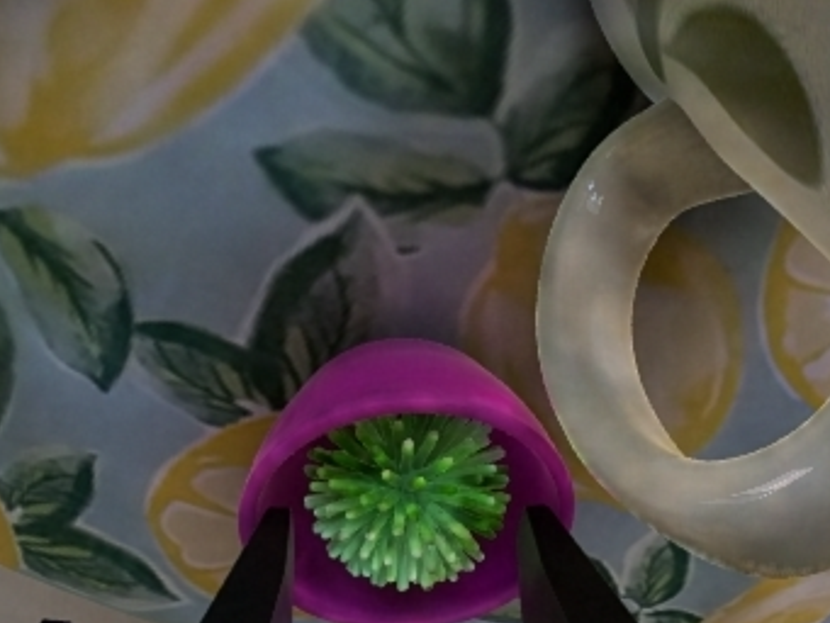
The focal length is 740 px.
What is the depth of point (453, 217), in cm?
12.8
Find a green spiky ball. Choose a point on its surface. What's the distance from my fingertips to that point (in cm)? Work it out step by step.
Where the fingertips would meet: at (407, 524), depth ≈ 12.7 cm
Green spiky ball: at (424, 504), depth ≈ 12.7 cm
Forward = object depth - fingertip depth = 12.7 - 12.7 = 0.0 cm
Right of the fingertips ≈ 0.3 cm
Down from the fingertips ≈ -0.4 cm
Distance = √(forward² + right² + down²) = √(0.0² + 0.3² + (-0.4)²) = 0.5 cm
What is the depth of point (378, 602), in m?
0.14
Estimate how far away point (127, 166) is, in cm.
12.1
